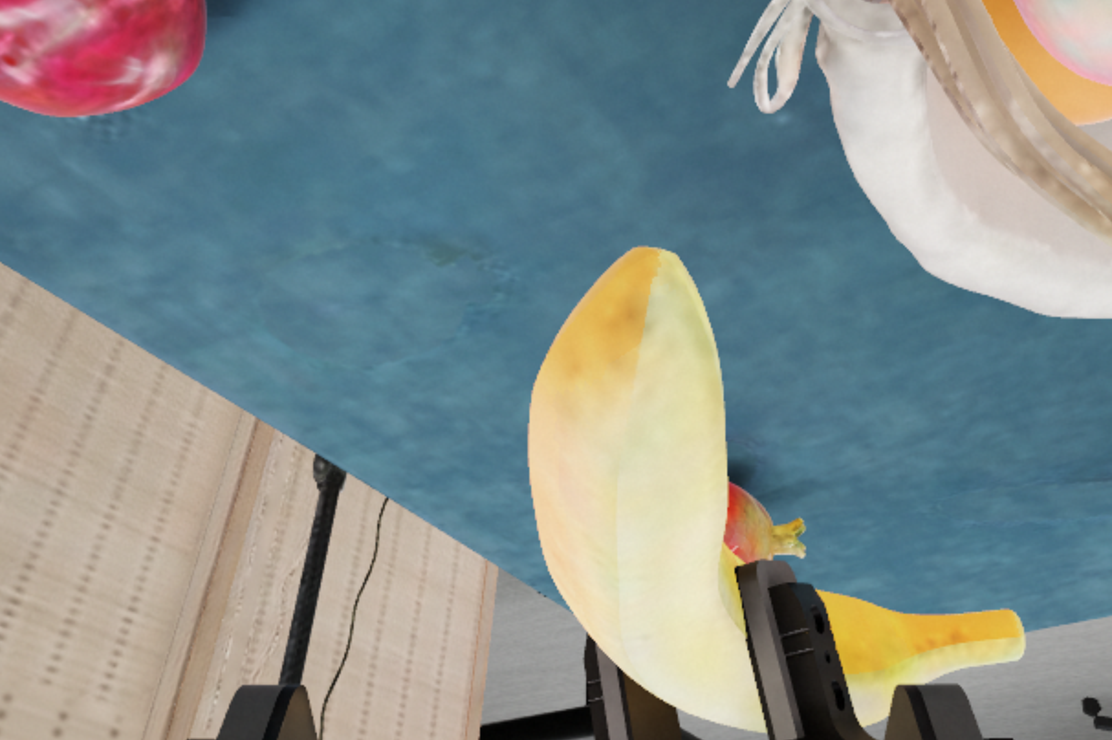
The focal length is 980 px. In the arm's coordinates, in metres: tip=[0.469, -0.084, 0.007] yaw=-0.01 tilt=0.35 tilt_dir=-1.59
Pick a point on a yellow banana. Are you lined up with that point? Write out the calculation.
Yellow banana: at (673, 614)
Where the gripper would land: (603, 426)
Gap right in the picture ≈ 0.014 m
Gap up in the picture ≈ -0.064 m
Picture right, in the arm's axes = (cos(yaw), sin(yaw)) = (cos(-0.01), sin(-0.01)) = (1.000, -0.010)
Picture up, in the arm's axes = (-sin(yaw), cos(yaw)) = (0.010, 1.000)
Move = gap right · picture right + gap up · picture up = 0.014 · (1.000, -0.010) + (-0.064) · (0.010, 1.000) = (0.013, -0.064) m
Goal = tip + move = (0.469, -0.084) + (0.013, -0.064) = (0.482, -0.148) m
Length of the move = √(0.013² + (-0.064)²) = 0.065 m
Lined up (within 0.02 m)? 0.065 ≥ 0.02, so no
